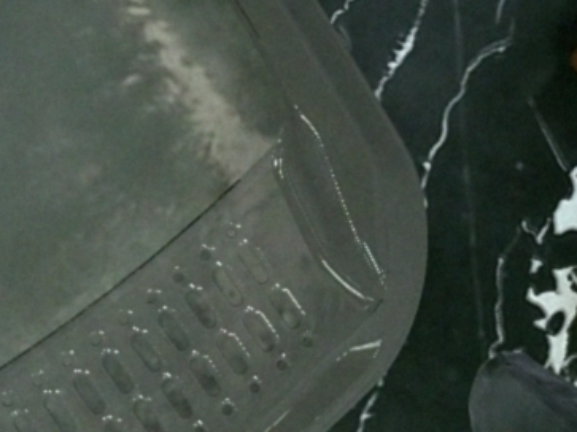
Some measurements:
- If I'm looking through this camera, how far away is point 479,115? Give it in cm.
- Around 41.5 cm.
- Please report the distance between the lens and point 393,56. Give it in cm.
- Around 41.2 cm.
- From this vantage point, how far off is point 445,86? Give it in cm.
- Close to 41.4 cm.
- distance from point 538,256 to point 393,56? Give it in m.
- About 0.092 m apart.
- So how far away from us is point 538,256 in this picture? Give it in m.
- Roughly 0.411 m from the viewpoint.
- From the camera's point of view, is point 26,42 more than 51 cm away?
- No.
